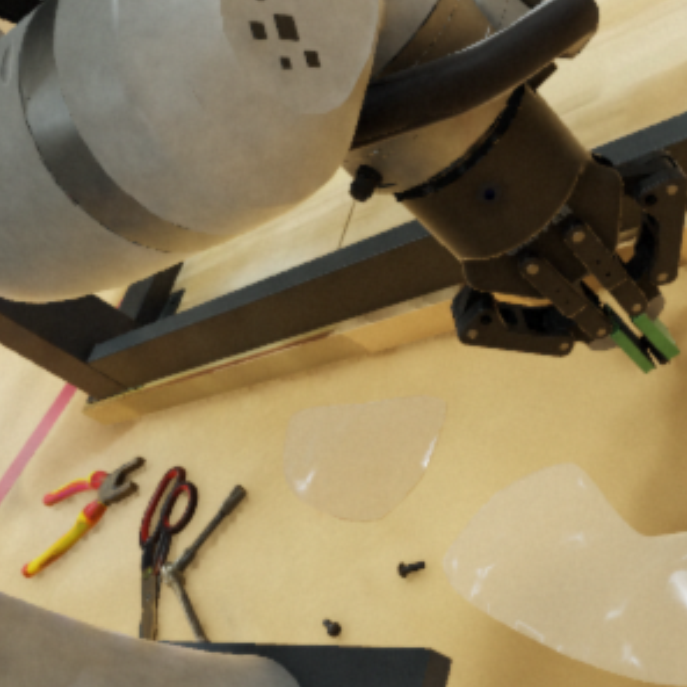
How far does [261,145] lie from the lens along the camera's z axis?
0.279 metres

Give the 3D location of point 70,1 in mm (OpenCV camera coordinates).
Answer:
(-77, -97, 283)

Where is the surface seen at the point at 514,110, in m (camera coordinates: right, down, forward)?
(0.068, -0.093, 0.387)

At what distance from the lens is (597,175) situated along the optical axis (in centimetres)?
42.6

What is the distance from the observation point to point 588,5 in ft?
1.206

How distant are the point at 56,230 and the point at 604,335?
0.272 metres

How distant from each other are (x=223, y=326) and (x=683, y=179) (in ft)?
1.826

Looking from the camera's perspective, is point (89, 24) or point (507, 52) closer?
point (89, 24)

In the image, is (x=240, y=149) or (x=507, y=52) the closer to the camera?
(x=240, y=149)

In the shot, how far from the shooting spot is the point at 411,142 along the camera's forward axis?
0.374 metres

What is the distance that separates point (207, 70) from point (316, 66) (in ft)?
0.115

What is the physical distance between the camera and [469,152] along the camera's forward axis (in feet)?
1.286

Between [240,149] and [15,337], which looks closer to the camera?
[240,149]

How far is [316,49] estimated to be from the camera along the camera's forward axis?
0.944ft

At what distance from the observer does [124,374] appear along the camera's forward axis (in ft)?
3.544

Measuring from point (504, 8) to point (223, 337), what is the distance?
594 mm

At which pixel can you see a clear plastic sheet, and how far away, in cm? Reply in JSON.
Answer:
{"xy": [674, 606], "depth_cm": 50.2}

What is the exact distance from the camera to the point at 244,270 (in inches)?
41.64
